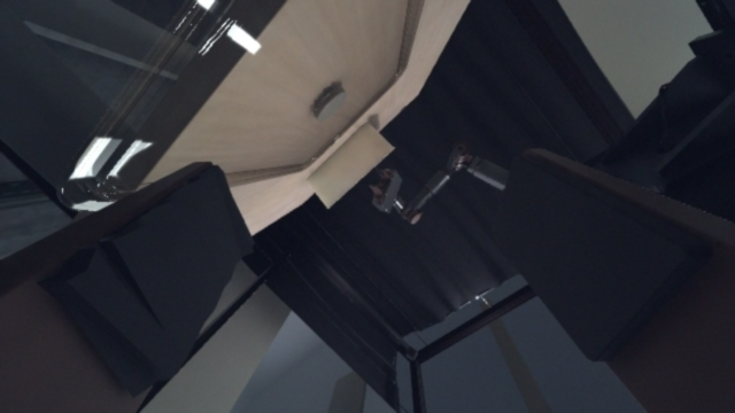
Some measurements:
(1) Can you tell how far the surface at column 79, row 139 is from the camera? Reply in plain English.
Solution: Roughly 159 millimetres from the viewpoint.
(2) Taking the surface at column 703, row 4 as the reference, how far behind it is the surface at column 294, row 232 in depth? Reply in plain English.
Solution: The surface at column 294, row 232 is 1306 millimetres farther back.
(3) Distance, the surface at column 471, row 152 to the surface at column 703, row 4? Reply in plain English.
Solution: My estimate is 1307 millimetres.
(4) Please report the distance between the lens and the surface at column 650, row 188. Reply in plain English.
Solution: The surface at column 650, row 188 sits about 379 millimetres away.
